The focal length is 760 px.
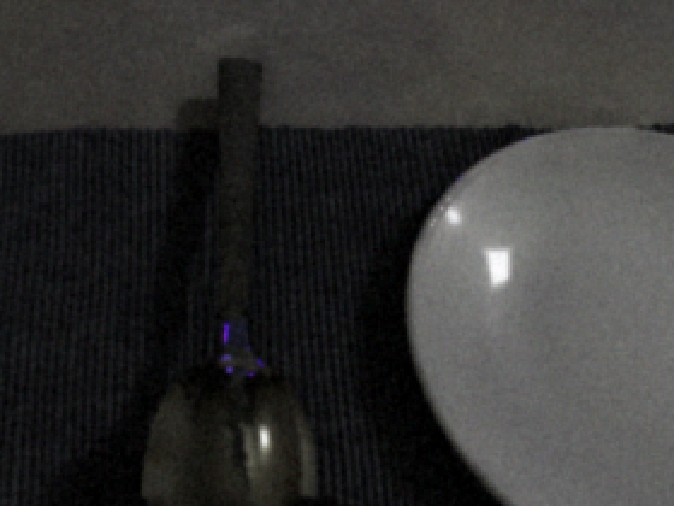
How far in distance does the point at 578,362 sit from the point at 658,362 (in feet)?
0.074

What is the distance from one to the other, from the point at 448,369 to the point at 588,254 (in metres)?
0.064

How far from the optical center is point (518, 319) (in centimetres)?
22.8

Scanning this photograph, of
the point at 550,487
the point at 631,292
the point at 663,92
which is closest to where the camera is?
the point at 550,487

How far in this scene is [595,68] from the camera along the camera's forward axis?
29.6cm

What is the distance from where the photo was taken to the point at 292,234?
24.0 cm

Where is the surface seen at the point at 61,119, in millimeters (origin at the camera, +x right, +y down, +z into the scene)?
(-94, -45, 253)

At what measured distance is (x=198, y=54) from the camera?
0.276 m

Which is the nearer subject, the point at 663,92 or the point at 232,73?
the point at 232,73

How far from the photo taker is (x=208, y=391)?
0.559 ft

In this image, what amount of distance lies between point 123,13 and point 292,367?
0.502 ft

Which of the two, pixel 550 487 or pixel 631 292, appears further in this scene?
pixel 631 292

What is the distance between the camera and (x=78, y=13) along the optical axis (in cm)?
27.9

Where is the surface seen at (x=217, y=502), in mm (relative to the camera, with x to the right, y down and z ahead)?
(-26, 53, 158)

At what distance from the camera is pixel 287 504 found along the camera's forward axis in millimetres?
164

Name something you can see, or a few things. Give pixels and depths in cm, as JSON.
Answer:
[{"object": "spoon", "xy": [232, 444], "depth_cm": 16.3}]

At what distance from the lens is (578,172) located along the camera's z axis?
0.253 meters

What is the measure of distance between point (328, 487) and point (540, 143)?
4.95 inches
